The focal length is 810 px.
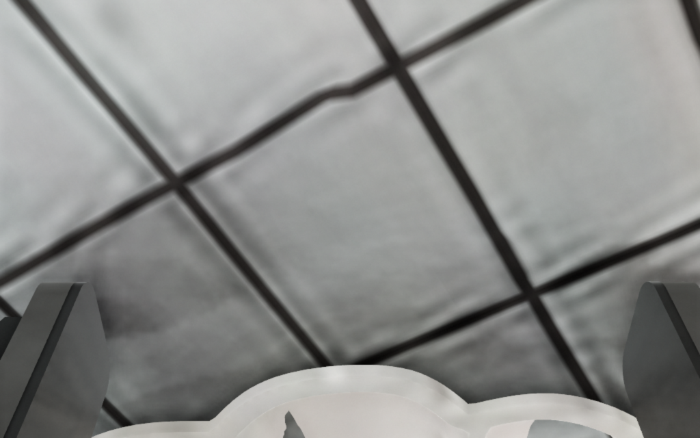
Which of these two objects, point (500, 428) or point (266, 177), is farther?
point (500, 428)

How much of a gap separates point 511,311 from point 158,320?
6.1 centimetres

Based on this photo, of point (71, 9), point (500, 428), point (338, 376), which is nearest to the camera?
point (71, 9)

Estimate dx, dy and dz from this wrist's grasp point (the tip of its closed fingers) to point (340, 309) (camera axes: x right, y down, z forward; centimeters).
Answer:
(-0.4, 0.2, 0.5)

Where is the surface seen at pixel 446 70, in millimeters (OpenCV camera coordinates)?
(14, -21, 115)

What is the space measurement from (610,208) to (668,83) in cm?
2.2

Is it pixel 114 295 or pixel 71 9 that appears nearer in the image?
pixel 71 9

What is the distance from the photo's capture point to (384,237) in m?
0.13

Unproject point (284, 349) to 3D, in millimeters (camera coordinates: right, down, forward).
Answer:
(-12, 23, 144)

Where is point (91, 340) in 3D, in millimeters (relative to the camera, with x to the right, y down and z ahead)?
(-40, 19, 125)

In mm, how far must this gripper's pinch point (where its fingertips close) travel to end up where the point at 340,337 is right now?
12

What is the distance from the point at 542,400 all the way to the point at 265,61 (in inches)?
2.85

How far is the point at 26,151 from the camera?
11.9 cm

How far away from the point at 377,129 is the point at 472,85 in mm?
15

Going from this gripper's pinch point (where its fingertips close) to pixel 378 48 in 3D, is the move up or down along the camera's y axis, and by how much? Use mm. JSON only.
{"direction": "up", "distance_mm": 37}

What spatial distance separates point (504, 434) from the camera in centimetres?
15.7

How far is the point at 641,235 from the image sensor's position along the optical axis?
0.13 meters

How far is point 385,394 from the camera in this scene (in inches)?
5.91

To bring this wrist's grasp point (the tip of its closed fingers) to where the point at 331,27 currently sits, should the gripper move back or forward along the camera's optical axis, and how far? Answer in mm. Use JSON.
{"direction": "back", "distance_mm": 23}

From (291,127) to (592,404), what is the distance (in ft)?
0.23

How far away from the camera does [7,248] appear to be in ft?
0.42

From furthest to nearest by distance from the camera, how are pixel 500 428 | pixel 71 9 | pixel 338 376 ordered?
pixel 500 428
pixel 338 376
pixel 71 9

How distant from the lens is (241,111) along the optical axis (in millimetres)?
118

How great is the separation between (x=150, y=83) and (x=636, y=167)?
7.4cm

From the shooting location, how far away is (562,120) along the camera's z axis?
11.9 centimetres

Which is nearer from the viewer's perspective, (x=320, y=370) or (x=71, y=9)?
(x=71, y=9)

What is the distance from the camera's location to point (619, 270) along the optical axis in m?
0.14
